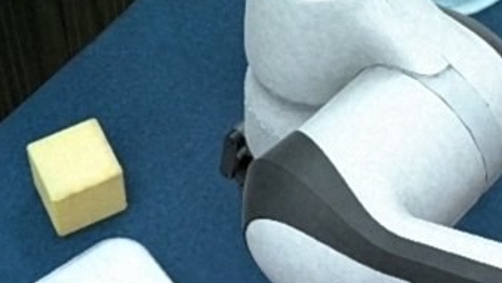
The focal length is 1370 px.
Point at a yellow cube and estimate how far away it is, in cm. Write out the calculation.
Pixel: (68, 169)
Edges: (59, 132), (97, 220)
Size in pixels = sqrt((97 - 59)^2 + (220 - 132)^2) = 96 px
Real size ≈ 9.6 cm
Distance from the camera = focal length * real size / size in pixels = 1370 * 9.6 / 96 = 137.0 cm
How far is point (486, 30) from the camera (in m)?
0.786
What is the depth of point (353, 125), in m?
0.717
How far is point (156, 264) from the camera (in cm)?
123.0
